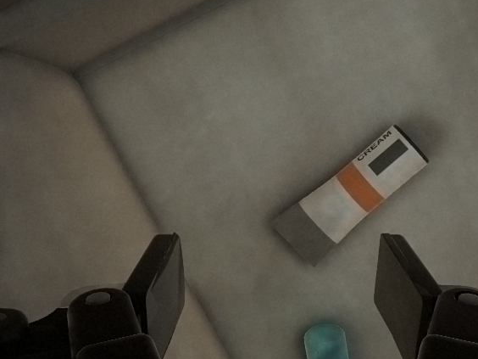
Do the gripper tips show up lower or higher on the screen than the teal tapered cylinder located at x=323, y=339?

In the photo, the gripper tips appear higher than the teal tapered cylinder located at x=323, y=339.

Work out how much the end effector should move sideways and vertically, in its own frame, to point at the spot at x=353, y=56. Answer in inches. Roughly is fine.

Go 2 inches right and 2 inches up.

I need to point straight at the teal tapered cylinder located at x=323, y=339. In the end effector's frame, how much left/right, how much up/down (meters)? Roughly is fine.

Shift 0.03 meters right and 0.12 meters down.

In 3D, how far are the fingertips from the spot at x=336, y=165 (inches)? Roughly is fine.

I estimate 7 inches.

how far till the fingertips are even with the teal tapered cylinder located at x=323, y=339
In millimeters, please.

Around 146 millimeters forward.

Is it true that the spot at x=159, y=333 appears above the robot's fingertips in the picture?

No.

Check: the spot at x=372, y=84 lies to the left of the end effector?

No

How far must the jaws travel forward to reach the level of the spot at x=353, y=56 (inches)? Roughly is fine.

About 7 inches.

